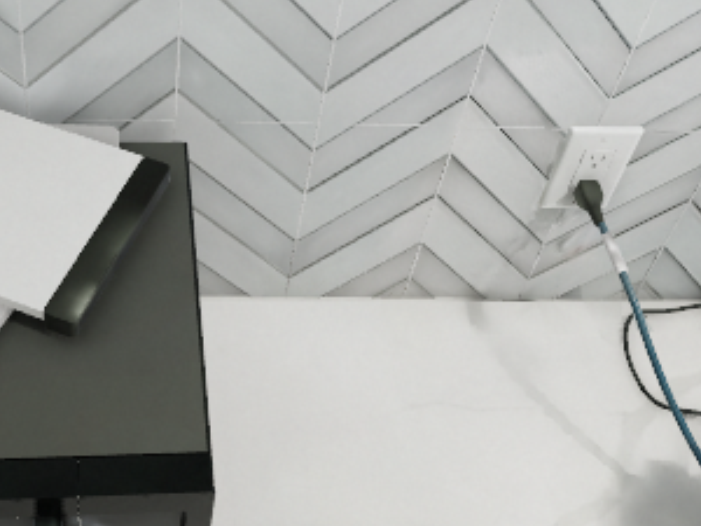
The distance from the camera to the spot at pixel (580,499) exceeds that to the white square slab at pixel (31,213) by 32.4 centimetres.
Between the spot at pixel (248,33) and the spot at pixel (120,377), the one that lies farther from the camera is the spot at pixel (248,33).
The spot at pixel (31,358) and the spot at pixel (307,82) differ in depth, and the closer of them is the spot at pixel (31,358).
